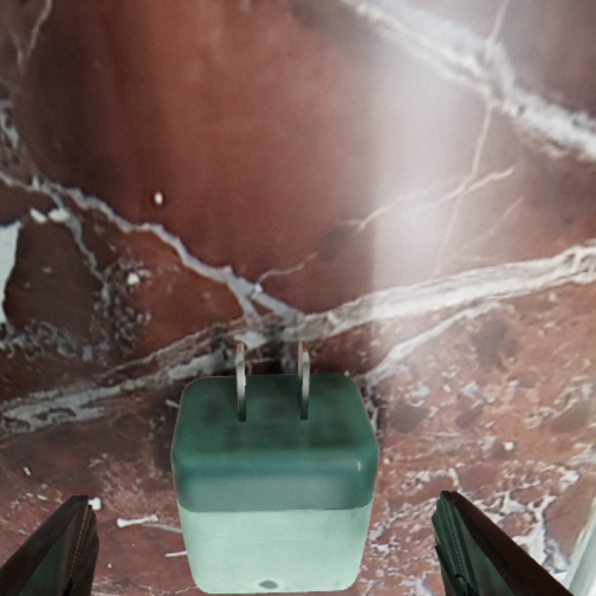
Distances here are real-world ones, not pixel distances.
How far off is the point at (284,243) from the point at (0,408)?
8.3 centimeters.

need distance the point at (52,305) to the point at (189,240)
3.5 centimeters.

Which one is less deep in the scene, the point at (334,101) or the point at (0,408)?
The point at (334,101).

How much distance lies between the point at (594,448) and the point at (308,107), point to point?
11.9 centimeters.

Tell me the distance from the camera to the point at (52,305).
8.8 centimeters.

